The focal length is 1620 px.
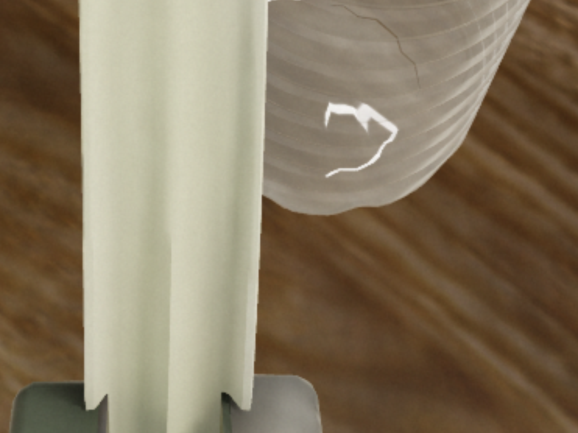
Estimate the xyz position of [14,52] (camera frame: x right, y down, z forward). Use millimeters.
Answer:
(-59, -36, 348)

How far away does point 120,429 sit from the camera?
11.4 cm

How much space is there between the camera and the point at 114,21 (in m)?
0.090

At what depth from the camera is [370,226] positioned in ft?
1.116

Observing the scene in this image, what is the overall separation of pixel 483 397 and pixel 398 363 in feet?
0.060

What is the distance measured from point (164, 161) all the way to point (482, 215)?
0.827 ft

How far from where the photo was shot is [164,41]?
90 mm

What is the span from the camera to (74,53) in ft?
1.146

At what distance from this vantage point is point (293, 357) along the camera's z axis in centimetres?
32.8

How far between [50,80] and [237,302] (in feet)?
0.818

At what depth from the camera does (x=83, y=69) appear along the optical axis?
0.298ft

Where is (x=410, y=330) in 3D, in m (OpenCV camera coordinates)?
(0.025, 0.023, 0.332)

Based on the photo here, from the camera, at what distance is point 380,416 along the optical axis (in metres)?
0.325

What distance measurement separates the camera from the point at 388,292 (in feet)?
1.099

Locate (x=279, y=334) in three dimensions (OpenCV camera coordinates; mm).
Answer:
(-2, 24, 329)
